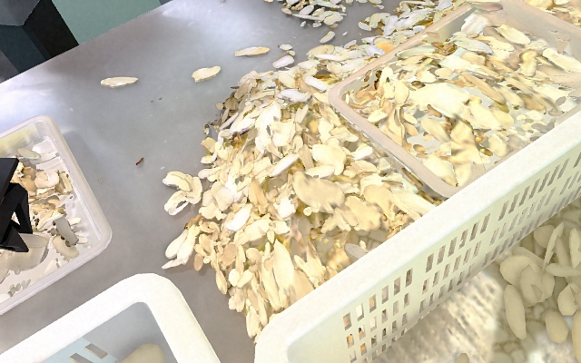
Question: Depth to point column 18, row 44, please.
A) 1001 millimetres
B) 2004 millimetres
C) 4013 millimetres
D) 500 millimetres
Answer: A) 1001 millimetres

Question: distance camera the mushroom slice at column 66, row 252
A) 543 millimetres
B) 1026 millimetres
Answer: A) 543 millimetres

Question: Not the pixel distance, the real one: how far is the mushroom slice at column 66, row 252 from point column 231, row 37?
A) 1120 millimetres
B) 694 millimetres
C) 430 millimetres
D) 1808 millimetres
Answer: C) 430 millimetres

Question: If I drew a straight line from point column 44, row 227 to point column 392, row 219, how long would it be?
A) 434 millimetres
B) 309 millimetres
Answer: A) 434 millimetres

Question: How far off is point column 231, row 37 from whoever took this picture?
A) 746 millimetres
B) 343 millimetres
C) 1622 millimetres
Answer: A) 746 millimetres

